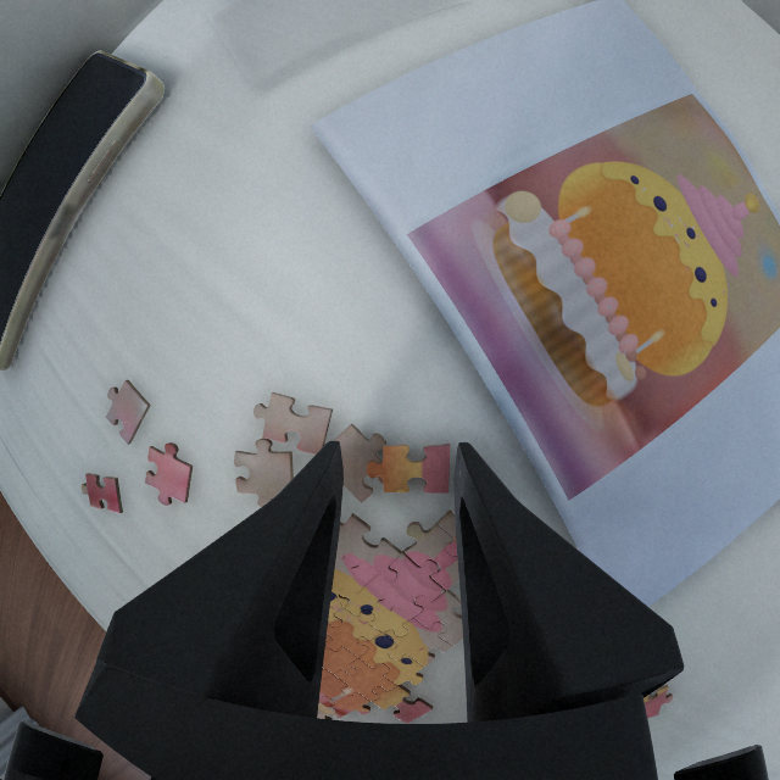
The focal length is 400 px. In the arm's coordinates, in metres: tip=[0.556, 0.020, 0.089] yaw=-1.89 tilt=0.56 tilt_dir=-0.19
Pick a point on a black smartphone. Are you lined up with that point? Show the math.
Black smartphone: pixel (60, 143)
Spot straight below the gripper: (401, 453)
Error right in the image ≈ -0.164 m
Error up in the image ≈ 0.135 m
Image right, in the arm's axes = (cos(yaw), sin(yaw)) = (cos(-1.89), sin(-1.89)) = (-0.314, -0.949)
Image up, in the arm's axes = (-sin(yaw), cos(yaw)) = (0.949, -0.314)
Move = error right · image right + error up · image up = -0.164 · (-0.314, -0.949) + 0.135 · (0.949, -0.314) = (0.180, 0.113) m
New position = tip + move = (0.556, 0.020) + (0.180, 0.113) = (0.736, 0.133) m
Distance to move = √(0.180² + 0.113²) = 0.213 m
Lined up (within 0.02 m)? 0.213 ≥ 0.02, so no
